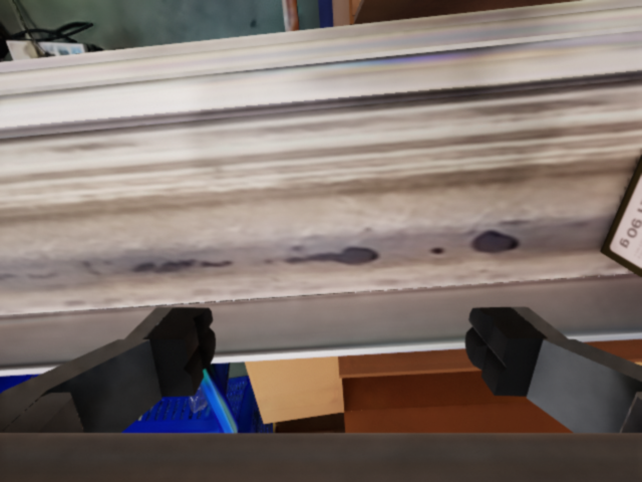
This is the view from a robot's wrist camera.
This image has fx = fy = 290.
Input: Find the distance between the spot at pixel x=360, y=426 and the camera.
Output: 16.5 inches
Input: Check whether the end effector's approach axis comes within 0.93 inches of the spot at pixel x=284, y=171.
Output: no
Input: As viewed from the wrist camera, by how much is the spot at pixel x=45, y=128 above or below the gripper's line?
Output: 2.4 inches up
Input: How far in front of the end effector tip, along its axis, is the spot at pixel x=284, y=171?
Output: 4.4 inches
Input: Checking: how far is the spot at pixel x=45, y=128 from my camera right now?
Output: 7.1 inches
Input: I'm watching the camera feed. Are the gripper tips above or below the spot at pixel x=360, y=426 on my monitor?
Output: above
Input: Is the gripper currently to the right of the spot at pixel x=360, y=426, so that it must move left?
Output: no
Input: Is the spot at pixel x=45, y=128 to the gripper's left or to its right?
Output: left
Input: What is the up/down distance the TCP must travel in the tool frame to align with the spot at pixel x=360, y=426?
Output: 13.0 inches down
